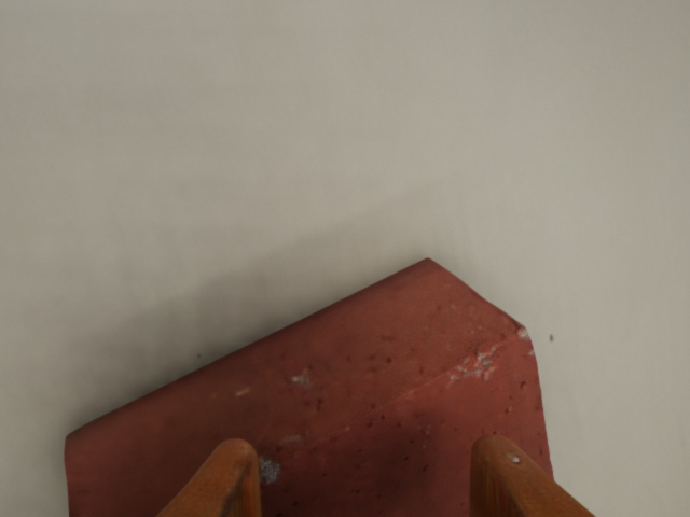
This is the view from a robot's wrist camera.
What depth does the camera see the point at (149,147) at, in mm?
It's about 164 mm away.
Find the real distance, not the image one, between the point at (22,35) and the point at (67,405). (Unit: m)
That's roughly 0.10 m.
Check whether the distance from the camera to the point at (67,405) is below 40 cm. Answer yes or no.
Yes
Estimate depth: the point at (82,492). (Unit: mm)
Its depth is about 160 mm.
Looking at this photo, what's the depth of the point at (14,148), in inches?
Depth: 6 in.
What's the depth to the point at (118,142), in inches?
Around 6 in.
